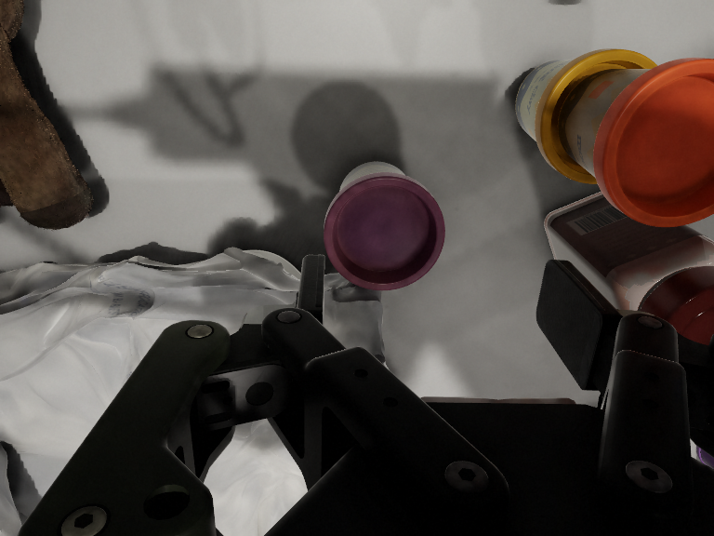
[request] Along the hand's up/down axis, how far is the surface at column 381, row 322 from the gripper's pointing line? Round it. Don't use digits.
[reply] two inches down
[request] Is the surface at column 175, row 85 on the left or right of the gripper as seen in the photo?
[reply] left
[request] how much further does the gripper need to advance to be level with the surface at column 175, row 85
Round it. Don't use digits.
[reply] four inches
